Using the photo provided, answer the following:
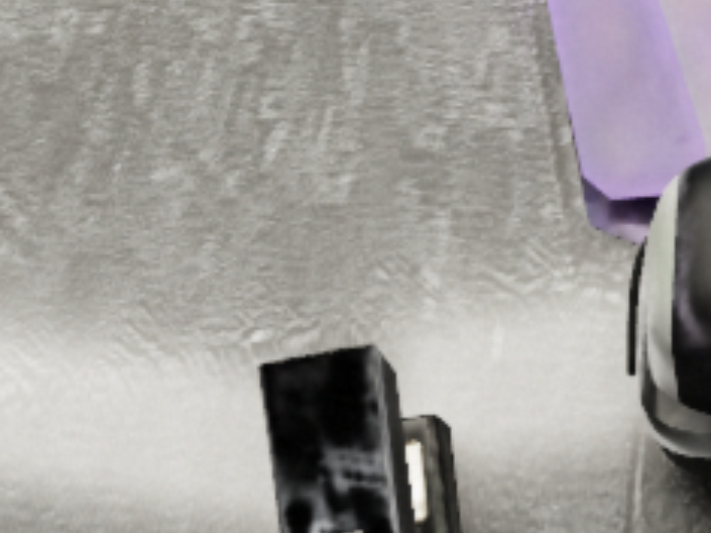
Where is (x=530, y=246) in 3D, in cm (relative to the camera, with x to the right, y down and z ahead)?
(4.1, -0.5, 117.7)

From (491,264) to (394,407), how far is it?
73 mm

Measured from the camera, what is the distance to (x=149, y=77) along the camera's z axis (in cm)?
122.1

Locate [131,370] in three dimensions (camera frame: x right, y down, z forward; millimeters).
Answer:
(-53, 24, 1186)

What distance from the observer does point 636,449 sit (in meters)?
1.148

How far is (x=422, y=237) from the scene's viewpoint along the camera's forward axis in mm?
1185

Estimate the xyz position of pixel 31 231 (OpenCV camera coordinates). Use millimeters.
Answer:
(-77, -8, 1209)

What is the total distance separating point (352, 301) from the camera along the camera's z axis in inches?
46.50

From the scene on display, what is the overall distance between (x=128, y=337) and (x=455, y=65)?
102mm

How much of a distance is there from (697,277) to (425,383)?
0.100m

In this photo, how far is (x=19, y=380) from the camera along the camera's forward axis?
119.1 cm

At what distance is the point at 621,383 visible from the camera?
1156 millimetres

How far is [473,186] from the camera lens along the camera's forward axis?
1188 millimetres

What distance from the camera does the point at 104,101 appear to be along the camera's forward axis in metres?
1.221

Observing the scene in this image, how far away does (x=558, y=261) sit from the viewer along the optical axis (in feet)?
3.851
